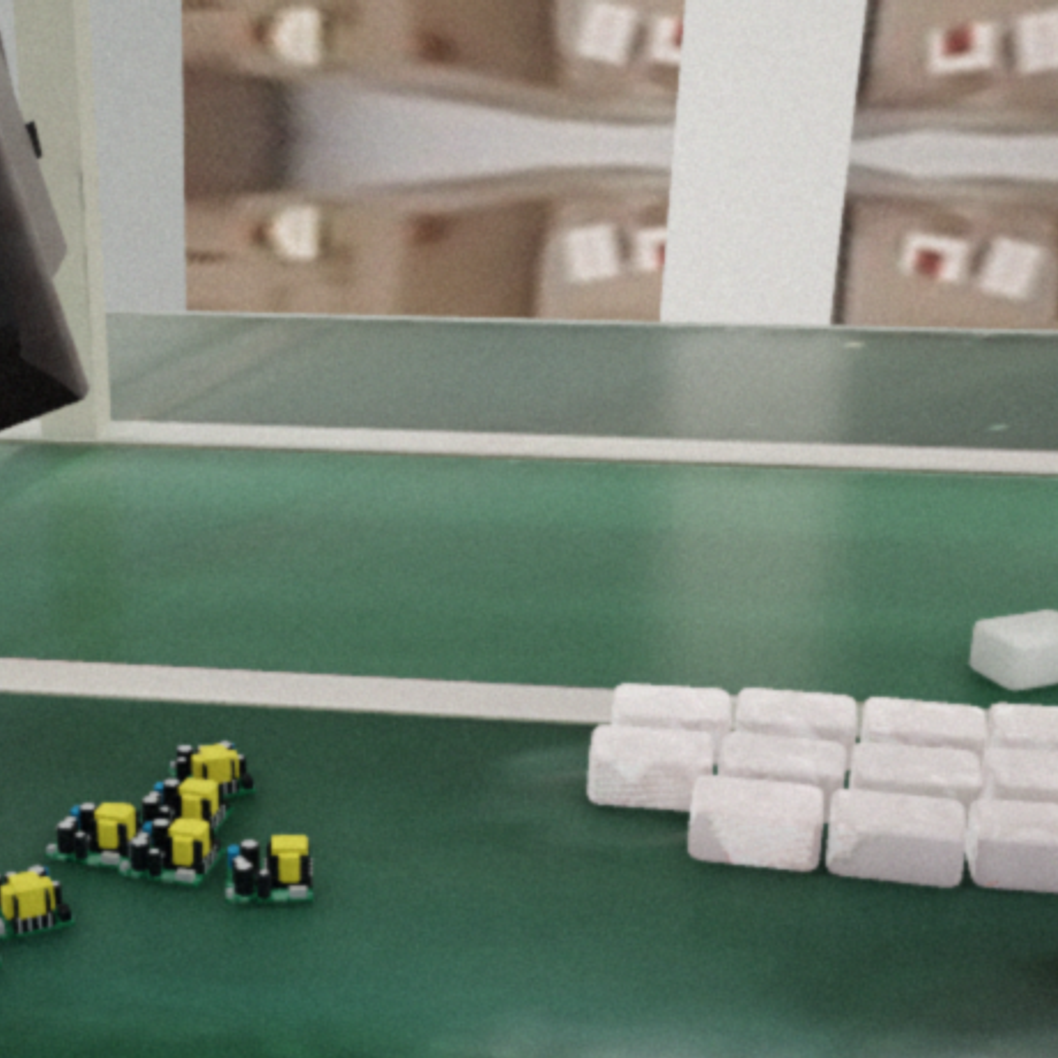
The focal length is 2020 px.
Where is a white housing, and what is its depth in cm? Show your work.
Position in the image: (877, 826)
Opposite edges: (828, 830), (965, 845)
Size in the image = √((965 - 828)² + (845 - 830)²) = 138 px
Real size ≈ 5.3 cm
Distance = focal length × real size / size in the image = 2020 × 5.3 / 138 = 77.6 cm
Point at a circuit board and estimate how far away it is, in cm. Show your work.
Position in the image: (178, 849)
Opposite edges: (128, 842), (220, 857)
Size in the image = √((220 - 128)² + (857 - 842)²) = 93 px
Real size ≈ 3.9 cm
Distance = focal length × real size / size in the image = 2020 × 3.9 / 93 = 84.7 cm
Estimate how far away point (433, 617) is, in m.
1.09
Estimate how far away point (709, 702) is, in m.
0.92
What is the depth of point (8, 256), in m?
0.36
